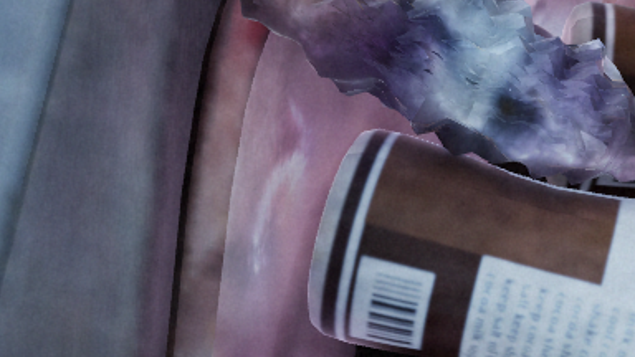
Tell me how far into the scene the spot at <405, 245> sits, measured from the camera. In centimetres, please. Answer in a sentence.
The z-distance from the camera to the spot at <405, 245> is 28.5 cm.
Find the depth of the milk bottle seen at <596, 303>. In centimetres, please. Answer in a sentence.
The scene depth at the milk bottle seen at <596, 303> is 27.7 cm.
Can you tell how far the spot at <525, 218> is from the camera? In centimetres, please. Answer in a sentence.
The z-distance from the camera to the spot at <525, 218> is 28.7 cm.
